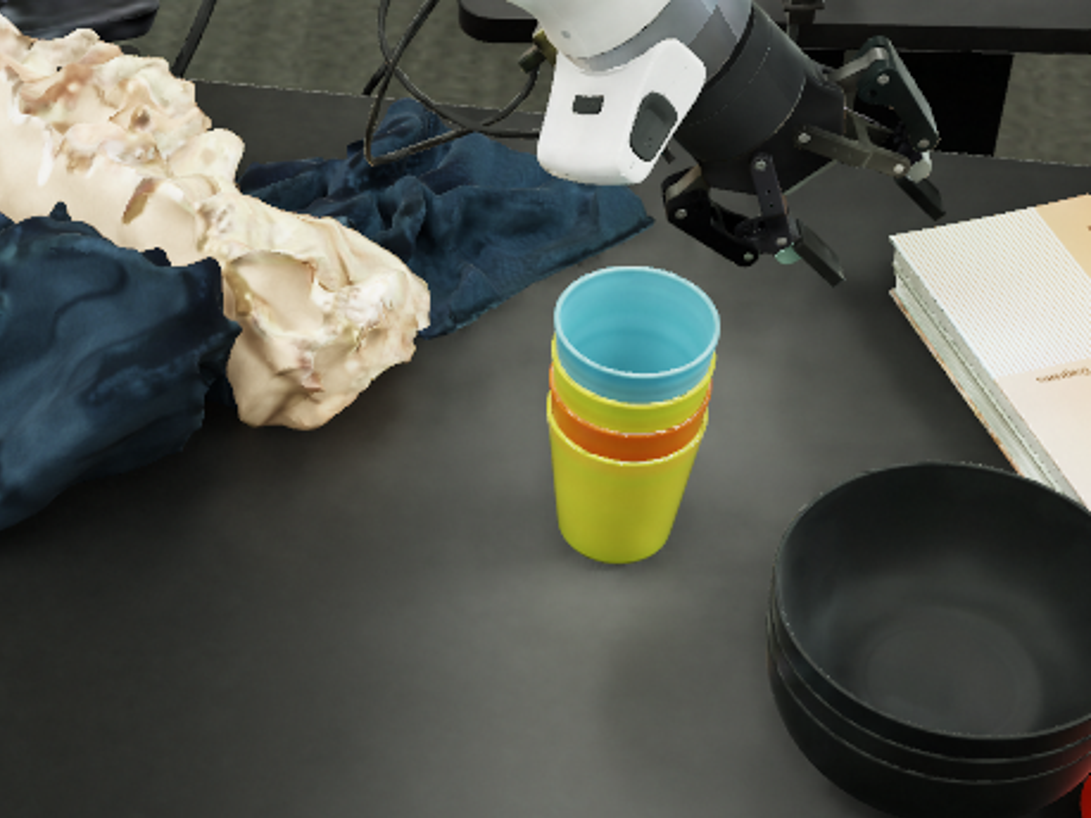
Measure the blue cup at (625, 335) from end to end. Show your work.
Physical size ≈ 7.7 cm
Endpoints: (556, 335), (719, 335)
Size in pixels = 719 - 556 = 163 px
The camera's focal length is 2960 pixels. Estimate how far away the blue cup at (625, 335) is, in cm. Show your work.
Depth = focal length · physical size / size in pixels = 2960 · 7.7 / 163 = 139.8 cm
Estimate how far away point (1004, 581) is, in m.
1.41
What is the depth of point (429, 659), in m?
1.43
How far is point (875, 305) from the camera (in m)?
1.62
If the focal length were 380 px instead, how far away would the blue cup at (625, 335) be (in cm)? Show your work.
Depth = focal length · physical size / size in pixels = 380 · 7.7 / 163 = 18.0 cm
